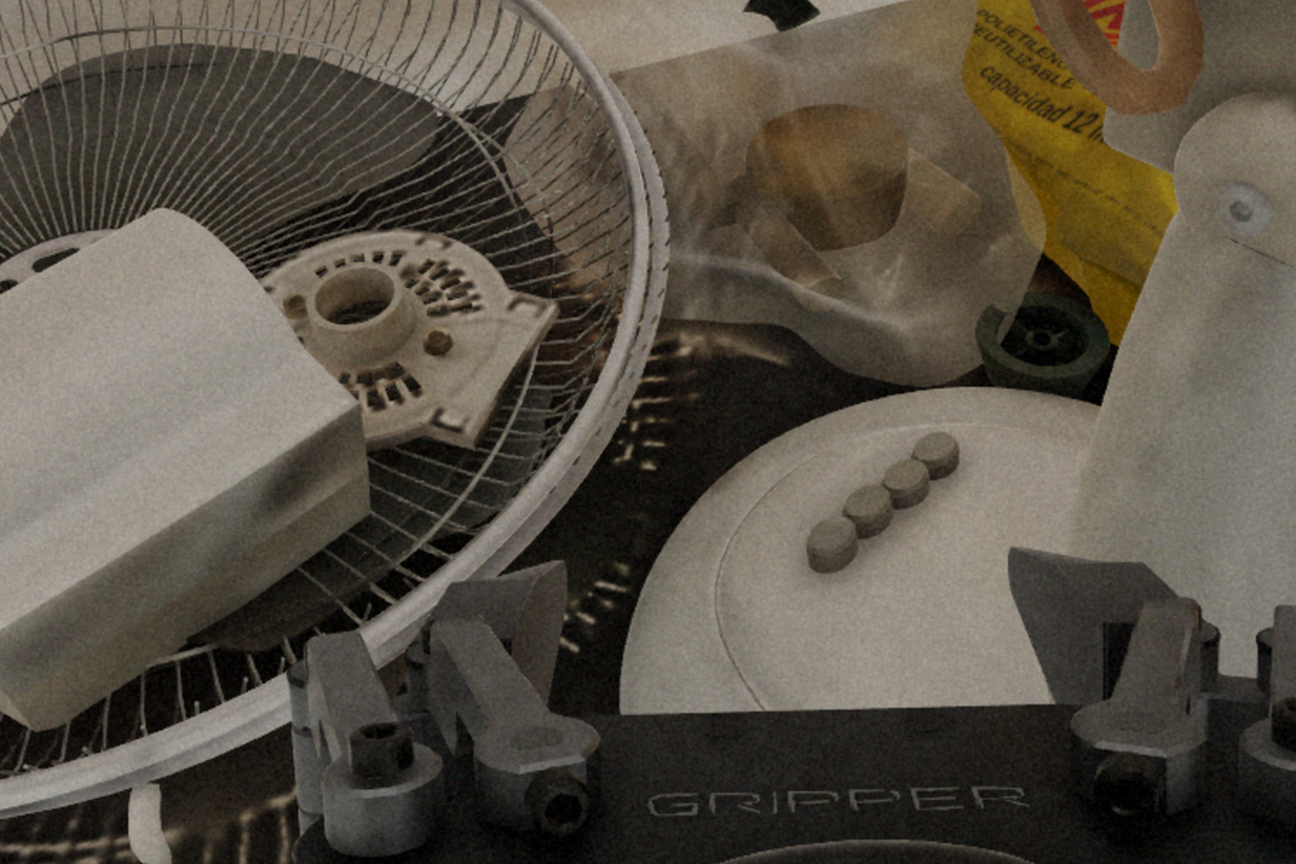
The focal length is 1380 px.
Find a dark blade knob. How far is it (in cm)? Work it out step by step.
Pixel: (1076, 347)
Opposite edges: (975, 333), (1108, 352)
Span in the image = √((1108 - 975)² + (352 - 333)²) = 134 px
Real span ≈ 4.8 cm
Distance from the camera = focal length × real span / span in the image = 1380 × 4.8 / 134 = 49.4 cm
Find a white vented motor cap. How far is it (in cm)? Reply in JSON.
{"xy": [464, 396], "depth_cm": 46.7}
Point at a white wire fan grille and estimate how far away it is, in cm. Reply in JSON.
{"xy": [566, 42], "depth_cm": 53.6}
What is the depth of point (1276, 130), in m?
0.243
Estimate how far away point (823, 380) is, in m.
0.533
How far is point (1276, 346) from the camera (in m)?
0.262
